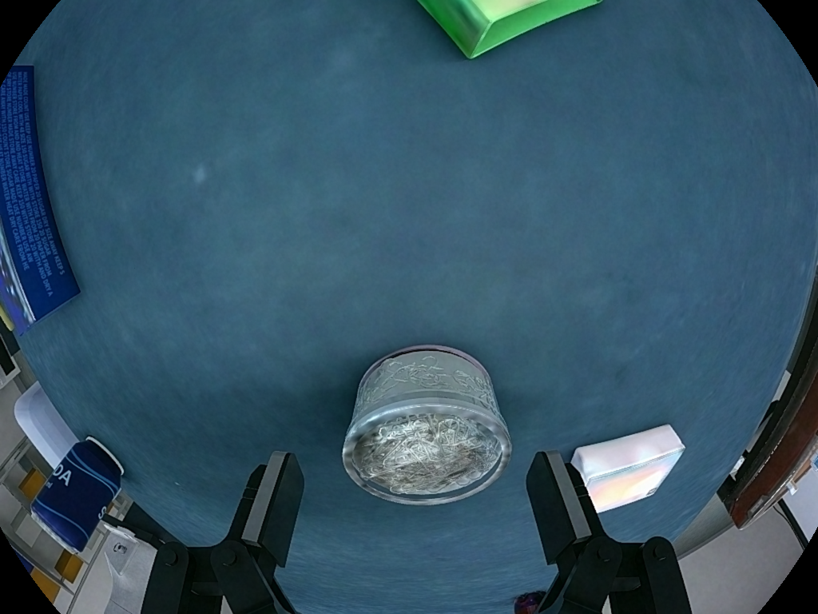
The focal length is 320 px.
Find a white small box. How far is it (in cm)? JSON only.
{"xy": [644, 461], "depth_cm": 13.0}
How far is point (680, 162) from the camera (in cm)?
8.6
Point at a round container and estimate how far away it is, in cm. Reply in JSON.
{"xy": [412, 363], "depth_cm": 11.3}
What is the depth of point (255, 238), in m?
0.106
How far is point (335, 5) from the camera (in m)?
0.070
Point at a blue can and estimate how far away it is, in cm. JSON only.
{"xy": [93, 482], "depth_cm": 15.3}
